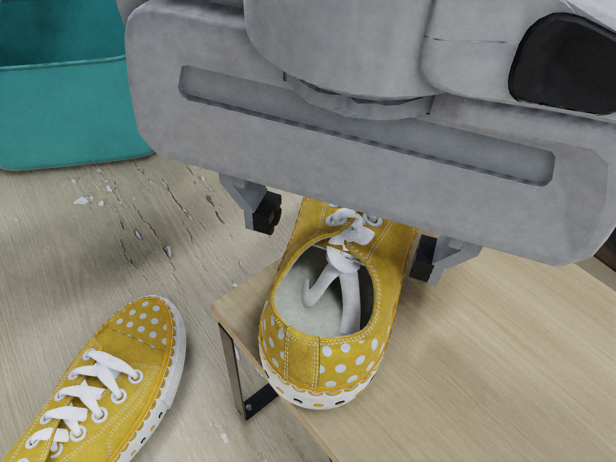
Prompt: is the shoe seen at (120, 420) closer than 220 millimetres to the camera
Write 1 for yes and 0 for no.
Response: 0

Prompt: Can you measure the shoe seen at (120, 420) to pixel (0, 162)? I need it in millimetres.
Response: Around 377 millimetres.

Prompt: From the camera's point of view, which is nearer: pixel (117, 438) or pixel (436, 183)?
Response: Pixel (436, 183).

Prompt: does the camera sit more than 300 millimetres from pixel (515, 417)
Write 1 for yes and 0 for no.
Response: 0

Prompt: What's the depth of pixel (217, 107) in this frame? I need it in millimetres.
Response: Around 187 millimetres.

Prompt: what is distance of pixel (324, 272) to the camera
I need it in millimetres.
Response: Around 246 millimetres.

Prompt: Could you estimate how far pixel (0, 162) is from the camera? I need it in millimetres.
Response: Around 555 millimetres.

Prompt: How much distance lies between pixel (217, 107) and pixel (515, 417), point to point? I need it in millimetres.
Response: Around 210 millimetres.

